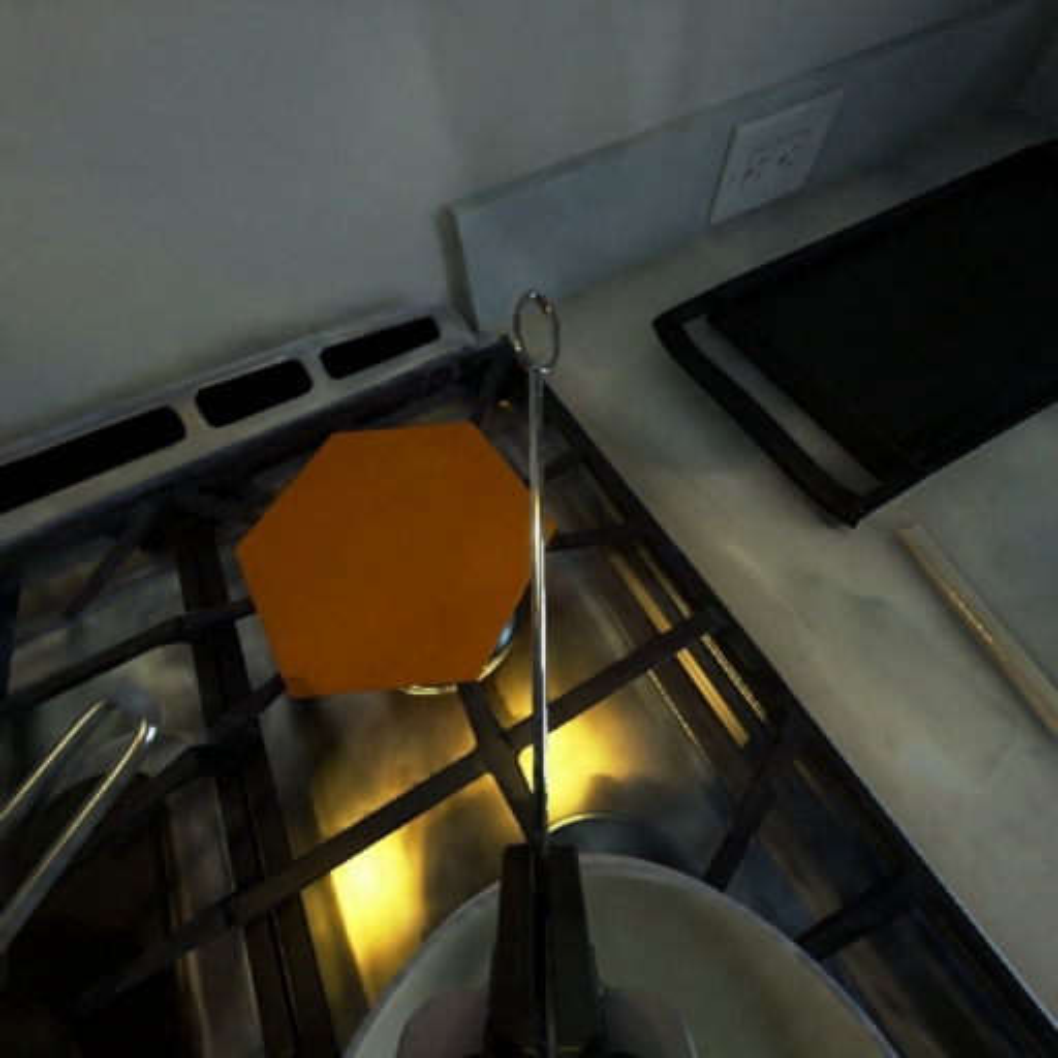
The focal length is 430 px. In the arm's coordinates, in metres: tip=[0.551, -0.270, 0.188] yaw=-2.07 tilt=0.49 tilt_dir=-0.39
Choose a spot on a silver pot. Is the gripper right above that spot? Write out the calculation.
Silver pot: at (141, 711)
Where the gripper would land: (552, 788)
Error right in the image ≈ -0.108 m
Error up in the image ≈ 0.036 m
Image right, in the arm's axes = (cos(yaw), sin(yaw)) = (cos(-2.07), sin(-2.07)) = (-0.479, -0.878)
Image up, in the arm's axes = (-sin(yaw), cos(yaw)) = (0.878, -0.479)
Move = error right × image right + error up × image up = -0.108 × (-0.479, -0.878) + 0.036 × (0.878, -0.479) = (0.083, 0.078) m
New position = tip + move = (0.551, -0.270) + (0.083, 0.078) = (0.634, -0.192) m
Distance to move = √(0.083² + 0.078²) = 0.114 m
Lined up (within 0.02 m)? 0.114 ≥ 0.02, so no
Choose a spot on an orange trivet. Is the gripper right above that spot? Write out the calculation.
Orange trivet: at (426, 600)
Where the gripper would land: (552, 788)
Error right in the image ≈ -0.068 m
Error up in the image ≈ 0.099 m
Image right, in the arm's axes = (cos(yaw), sin(yaw)) = (cos(-2.07), sin(-2.07)) = (-0.479, -0.878)
Image up, in the arm's axes = (-sin(yaw), cos(yaw)) = (0.878, -0.479)
Move = error right × image right + error up × image up = -0.068 × (-0.479, -0.878) + 0.099 × (0.878, -0.479) = (0.119, 0.012) m
New position = tip + move = (0.551, -0.270) + (0.119, 0.012) = (0.670, -0.258) m
Distance to move = √(0.119² + 0.012²) = 0.120 m
Lined up (within 0.02 m)? 0.120 ≥ 0.02, so no
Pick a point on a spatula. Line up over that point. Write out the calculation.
Spatula: at (928, 558)
Where the gripper would land: (552, 788)
Error right in the image ≈ 0.247 m
Error up in the image ≈ 0.131 m
Image right, in the arm's axes = (cos(yaw), sin(yaw)) = (cos(-2.07), sin(-2.07)) = (-0.479, -0.878)
Image up, in the arm's axes = (-sin(yaw), cos(yaw)) = (0.878, -0.479)
Move = error right × image right + error up × image up = 0.247 × (-0.479, -0.878) + 0.131 × (0.878, -0.479) = (-0.003, -0.280) m
New position = tip + move = (0.551, -0.270) + (-0.003, -0.280) = (0.548, -0.550) m
Distance to move = √((-0.003)² + (-0.280)²) = 0.280 m
Lined up before moving (within 0.02 m)? 0.280 ≥ 0.02, so no
